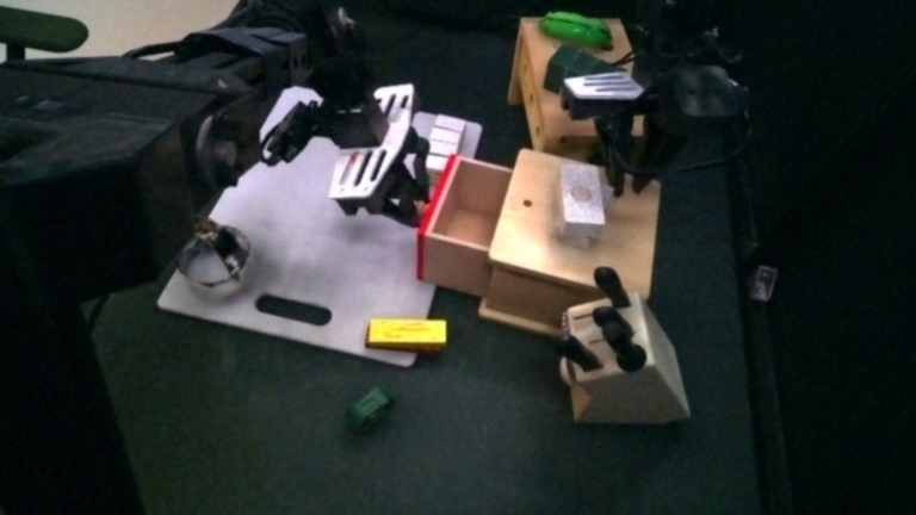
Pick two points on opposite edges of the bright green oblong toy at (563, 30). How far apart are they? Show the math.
Actual size ~ 8.8 cm
Edges: (537, 24), (610, 42)
Size in the image = sqrt((610 - 537)**2 + (42 - 24)**2) = 75 px
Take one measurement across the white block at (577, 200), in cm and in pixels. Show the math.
Actual size ~ 3.9 cm
Edges: (558, 202), (602, 198)
Size in the image = sqrt((602 - 558)**2 + (202 - 198)**2) = 44 px
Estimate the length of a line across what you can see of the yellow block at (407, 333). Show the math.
Actual size ~ 7.5 cm
Edges: (370, 333), (446, 333)
Size in the image = 446 - 370 = 76 px
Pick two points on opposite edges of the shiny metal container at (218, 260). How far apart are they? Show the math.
Actual size ~ 8.0 cm
Edges: (203, 297), (232, 227)
Size in the image = sqrt((232 - 203)**2 + (297 - 227)**2) = 76 px
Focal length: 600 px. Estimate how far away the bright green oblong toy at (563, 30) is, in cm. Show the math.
Depth = focal length * actual size / size in the image = 600 * 8.8 / 75 = 70.4 cm
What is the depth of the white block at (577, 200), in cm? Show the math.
Depth = focal length * actual size / size in the image = 600 * 3.9 / 44 = 53.2 cm
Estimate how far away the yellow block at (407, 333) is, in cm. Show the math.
Depth = focal length * actual size / size in the image = 600 * 7.5 / 76 = 59.2 cm
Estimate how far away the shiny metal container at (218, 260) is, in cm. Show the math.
Depth = focal length * actual size / size in the image = 600 * 8.0 / 76 = 63.2 cm
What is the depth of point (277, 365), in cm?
59.0
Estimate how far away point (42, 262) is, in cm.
15.5
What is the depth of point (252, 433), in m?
0.55
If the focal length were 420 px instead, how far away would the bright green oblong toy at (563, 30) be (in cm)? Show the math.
Depth = focal length * actual size / size in the image = 420 * 8.8 / 75 = 49.3 cm
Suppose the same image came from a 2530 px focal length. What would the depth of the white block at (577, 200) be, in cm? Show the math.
Depth = focal length * actual size / size in the image = 2530 * 3.9 / 44 = 224.2 cm
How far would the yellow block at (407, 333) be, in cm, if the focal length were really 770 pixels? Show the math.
Depth = focal length * actual size / size in the image = 770 * 7.5 / 76 = 76.0 cm
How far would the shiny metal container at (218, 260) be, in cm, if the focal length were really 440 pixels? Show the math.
Depth = focal length * actual size / size in the image = 440 * 8.0 / 76 = 46.3 cm
